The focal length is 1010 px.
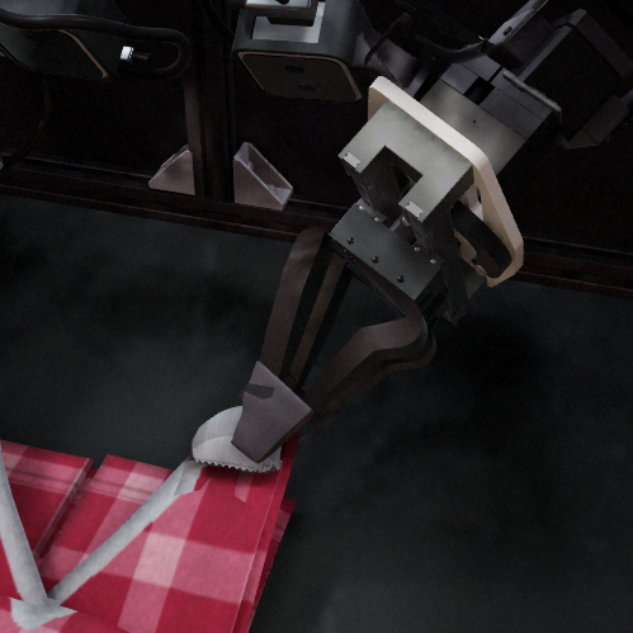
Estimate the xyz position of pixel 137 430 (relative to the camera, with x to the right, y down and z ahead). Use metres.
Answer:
(-0.076, 0.049, 0.429)

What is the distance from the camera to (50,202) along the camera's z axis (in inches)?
22.24

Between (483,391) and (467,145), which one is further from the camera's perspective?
(483,391)

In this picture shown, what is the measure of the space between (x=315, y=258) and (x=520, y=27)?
113 mm

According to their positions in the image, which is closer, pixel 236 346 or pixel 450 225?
pixel 450 225

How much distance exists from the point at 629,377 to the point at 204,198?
23.5 centimetres

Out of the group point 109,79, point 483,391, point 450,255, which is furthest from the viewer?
point 483,391

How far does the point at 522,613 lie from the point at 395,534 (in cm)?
5.6

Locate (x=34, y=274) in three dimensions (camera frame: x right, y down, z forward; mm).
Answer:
(-143, -21, 513)

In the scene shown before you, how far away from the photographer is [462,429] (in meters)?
0.431

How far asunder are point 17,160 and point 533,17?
262 mm

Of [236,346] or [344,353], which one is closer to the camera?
[344,353]

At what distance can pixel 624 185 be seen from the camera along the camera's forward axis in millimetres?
492

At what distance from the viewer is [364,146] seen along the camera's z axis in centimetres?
29.4

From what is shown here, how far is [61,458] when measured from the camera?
40.3 cm

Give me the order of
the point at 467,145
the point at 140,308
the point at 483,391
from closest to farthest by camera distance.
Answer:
the point at 467,145 → the point at 483,391 → the point at 140,308

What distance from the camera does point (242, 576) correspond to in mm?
334

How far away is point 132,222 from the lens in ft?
1.805

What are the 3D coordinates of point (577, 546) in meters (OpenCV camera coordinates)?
(0.100, 0.088, 0.384)

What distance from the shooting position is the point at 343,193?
21.45 inches

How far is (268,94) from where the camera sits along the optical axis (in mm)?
411

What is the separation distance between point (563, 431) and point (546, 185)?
0.137 metres

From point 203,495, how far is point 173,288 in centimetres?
17.0
